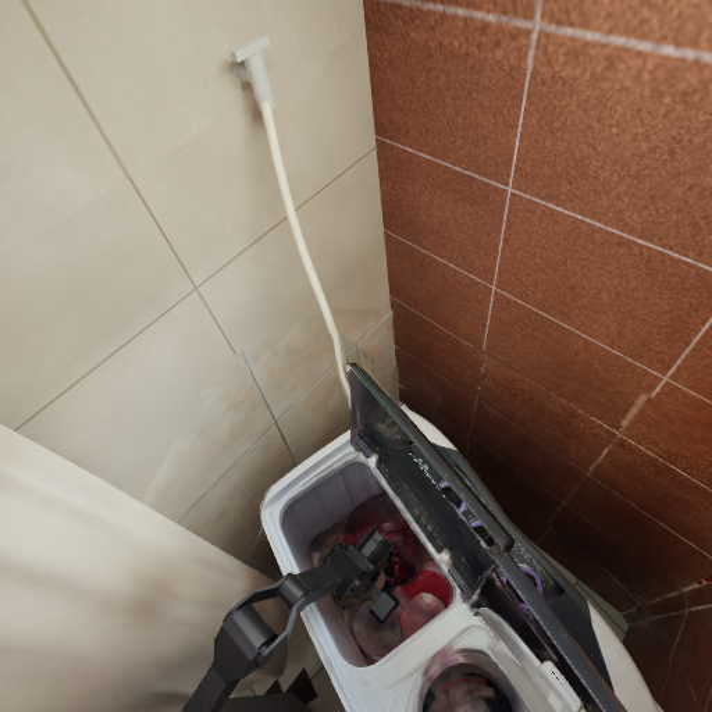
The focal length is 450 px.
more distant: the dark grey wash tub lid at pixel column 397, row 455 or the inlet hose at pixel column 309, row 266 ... dark grey wash tub lid
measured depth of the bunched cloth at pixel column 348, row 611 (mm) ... 1132
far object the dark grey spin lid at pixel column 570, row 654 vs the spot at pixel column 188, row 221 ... spot at pixel column 188, row 221
